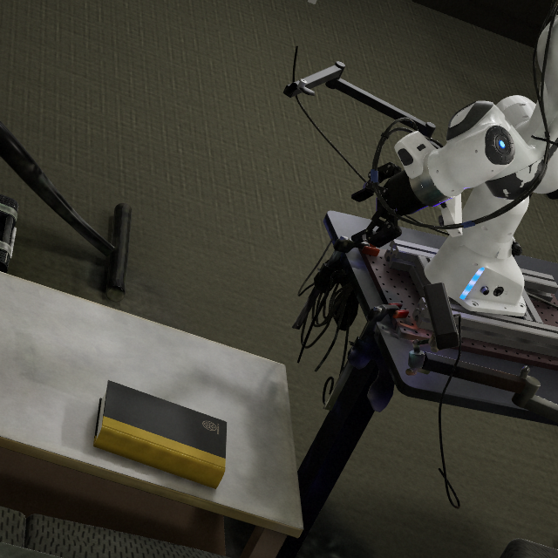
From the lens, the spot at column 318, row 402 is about 16.6 feet away.
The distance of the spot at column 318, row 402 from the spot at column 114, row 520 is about 3.8 feet.
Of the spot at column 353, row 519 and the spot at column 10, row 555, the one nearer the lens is the spot at column 10, row 555.
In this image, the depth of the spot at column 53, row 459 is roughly 11.9 feet.
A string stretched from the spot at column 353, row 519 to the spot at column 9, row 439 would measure 4.2 feet.
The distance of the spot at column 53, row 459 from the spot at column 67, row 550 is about 0.6 feet.
